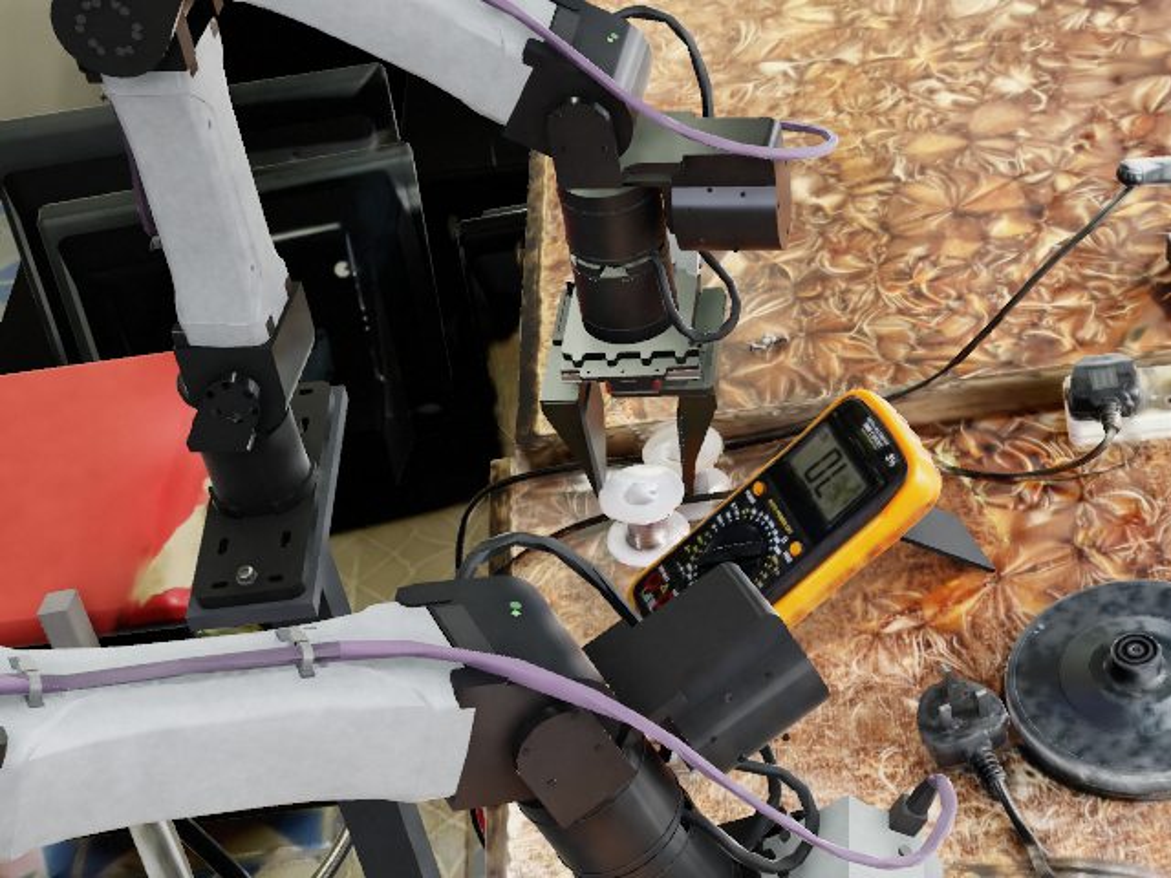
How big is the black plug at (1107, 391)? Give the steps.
Physical span ≈ 4.4 cm
Edges: (1070, 385), (1143, 398)
Span in pixels = √((1143 - 1070)² + (398 - 385)²) = 74 px
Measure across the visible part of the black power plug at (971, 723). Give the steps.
Physical span ≈ 4.8 cm
Edges: (946, 767), (991, 691)
Span in pixels = √((991 - 946)² + (767 - 691)²) = 88 px
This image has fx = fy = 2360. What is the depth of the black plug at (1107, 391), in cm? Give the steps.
Depth = focal length × physical span / span in pixels = 2360 × 4.4 / 74 = 140.3 cm
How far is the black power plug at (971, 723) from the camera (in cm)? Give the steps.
Depth = focal length × physical span / span in pixels = 2360 × 4.8 / 88 = 128.7 cm
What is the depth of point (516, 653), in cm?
86.5
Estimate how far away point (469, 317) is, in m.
3.244
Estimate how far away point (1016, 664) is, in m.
1.298
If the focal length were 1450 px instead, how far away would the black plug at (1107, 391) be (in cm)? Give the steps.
Depth = focal length × physical span / span in pixels = 1450 × 4.4 / 74 = 86.2 cm
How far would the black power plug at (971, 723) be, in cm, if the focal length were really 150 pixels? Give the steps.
Depth = focal length × physical span / span in pixels = 150 × 4.8 / 88 = 8.2 cm
